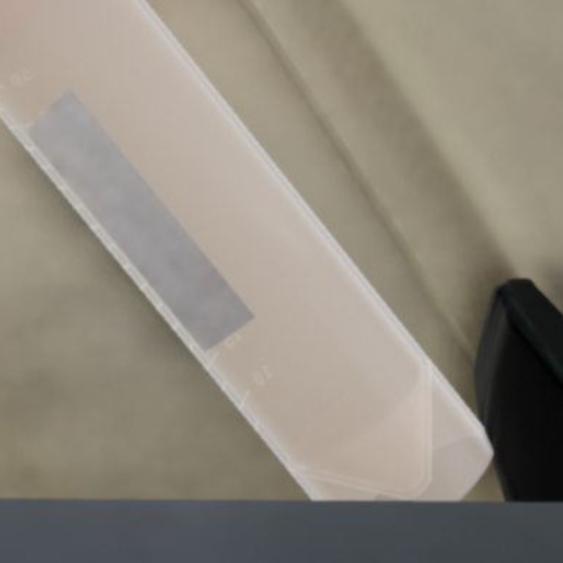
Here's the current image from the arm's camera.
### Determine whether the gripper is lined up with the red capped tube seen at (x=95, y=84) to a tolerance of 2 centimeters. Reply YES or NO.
NO

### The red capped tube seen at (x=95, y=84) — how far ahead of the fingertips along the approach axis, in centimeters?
~1.3 centimeters

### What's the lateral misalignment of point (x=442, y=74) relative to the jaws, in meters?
0.038 meters right

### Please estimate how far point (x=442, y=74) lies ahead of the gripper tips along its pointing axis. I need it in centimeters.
~1.3 centimeters

